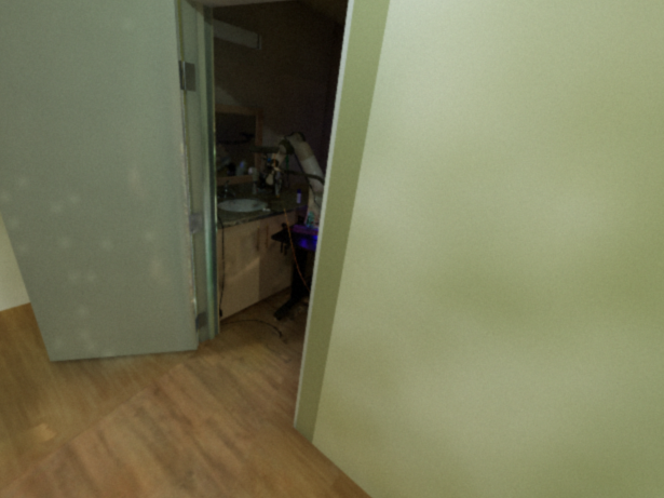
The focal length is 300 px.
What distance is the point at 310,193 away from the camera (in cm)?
226.0

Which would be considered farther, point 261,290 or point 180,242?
point 261,290

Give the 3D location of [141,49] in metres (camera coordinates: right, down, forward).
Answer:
(-0.880, -0.874, 1.285)

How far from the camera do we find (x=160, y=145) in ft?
4.79

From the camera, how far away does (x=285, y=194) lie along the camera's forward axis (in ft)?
9.21

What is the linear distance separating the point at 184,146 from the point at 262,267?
120.3cm

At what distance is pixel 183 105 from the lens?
4.751 ft

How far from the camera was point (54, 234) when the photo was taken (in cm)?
148.8

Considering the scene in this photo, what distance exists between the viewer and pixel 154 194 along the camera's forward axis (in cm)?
155.0

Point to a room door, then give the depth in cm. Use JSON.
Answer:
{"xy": [61, 71], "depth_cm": 123.4}

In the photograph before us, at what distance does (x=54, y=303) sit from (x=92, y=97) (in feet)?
3.77

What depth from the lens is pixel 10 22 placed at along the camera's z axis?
3.699ft

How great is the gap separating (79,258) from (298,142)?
4.820 feet

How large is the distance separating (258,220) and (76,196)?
1.08 meters

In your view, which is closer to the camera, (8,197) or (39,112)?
(39,112)

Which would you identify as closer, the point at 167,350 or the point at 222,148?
the point at 167,350

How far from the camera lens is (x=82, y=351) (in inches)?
71.10

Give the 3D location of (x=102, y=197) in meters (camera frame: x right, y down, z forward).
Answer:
(-1.222, -0.262, 1.480)
